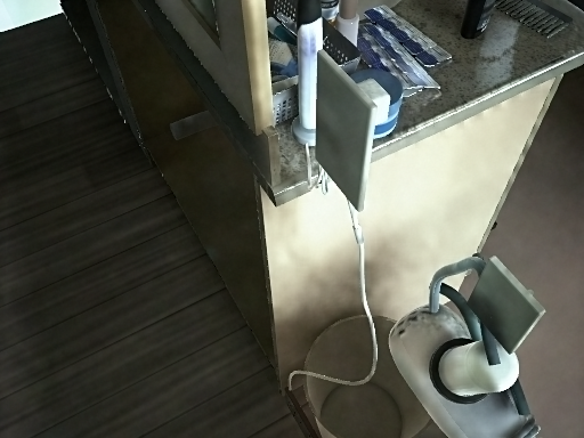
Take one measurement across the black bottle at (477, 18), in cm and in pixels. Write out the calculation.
Real size ≈ 3.7 cm
Endpoints: (463, 15), (488, 21)
Size in pixels = sqrt((488 - 463)^2 + (21 - 15)^2) = 26 px
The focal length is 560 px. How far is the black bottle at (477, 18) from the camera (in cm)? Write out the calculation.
Depth = focal length * real size / size in pixels = 560 * 3.7 / 26 = 79.7 cm
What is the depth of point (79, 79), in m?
2.01
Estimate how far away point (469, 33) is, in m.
0.80
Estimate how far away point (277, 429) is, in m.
1.29
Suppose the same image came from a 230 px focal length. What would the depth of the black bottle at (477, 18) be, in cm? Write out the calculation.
Depth = focal length * real size / size in pixels = 230 * 3.7 / 26 = 32.7 cm
